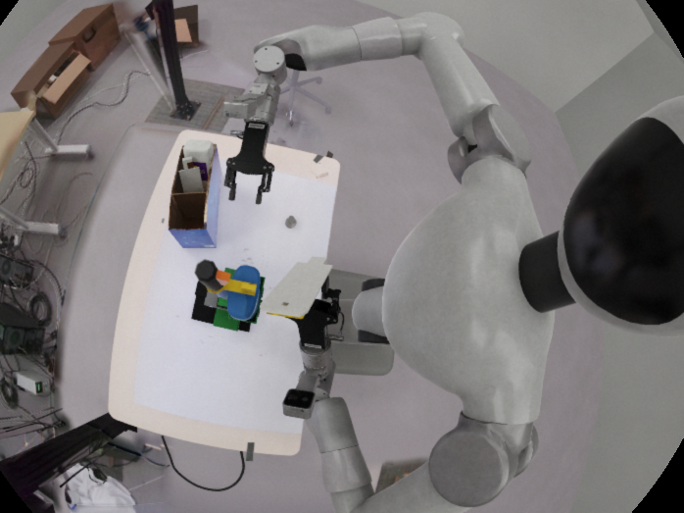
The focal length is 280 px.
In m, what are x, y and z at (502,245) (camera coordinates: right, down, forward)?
(0.171, -0.010, 0.260)

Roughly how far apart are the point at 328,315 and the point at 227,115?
328 mm

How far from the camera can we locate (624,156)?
0.287 ft

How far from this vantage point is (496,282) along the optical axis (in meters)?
0.250

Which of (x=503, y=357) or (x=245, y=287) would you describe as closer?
(x=503, y=357)

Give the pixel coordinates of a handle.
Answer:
(208,269)

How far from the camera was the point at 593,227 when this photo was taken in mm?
115

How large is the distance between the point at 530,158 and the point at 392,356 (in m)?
1.099

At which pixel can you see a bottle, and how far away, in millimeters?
[193,147], 583 millimeters

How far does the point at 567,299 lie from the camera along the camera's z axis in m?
0.198

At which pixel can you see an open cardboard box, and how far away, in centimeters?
(187, 208), 65.9 centimeters

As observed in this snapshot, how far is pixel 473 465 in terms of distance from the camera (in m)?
0.215

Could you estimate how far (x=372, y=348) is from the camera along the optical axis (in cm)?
121.2

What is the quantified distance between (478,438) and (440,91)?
1.657 ft

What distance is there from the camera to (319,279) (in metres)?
0.368

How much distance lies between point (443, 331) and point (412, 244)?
0.136 metres

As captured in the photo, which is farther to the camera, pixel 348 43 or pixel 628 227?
pixel 348 43

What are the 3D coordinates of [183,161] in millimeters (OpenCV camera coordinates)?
(-395, -236, 580)

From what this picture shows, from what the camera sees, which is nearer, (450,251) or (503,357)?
(503,357)

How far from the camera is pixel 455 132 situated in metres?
0.404
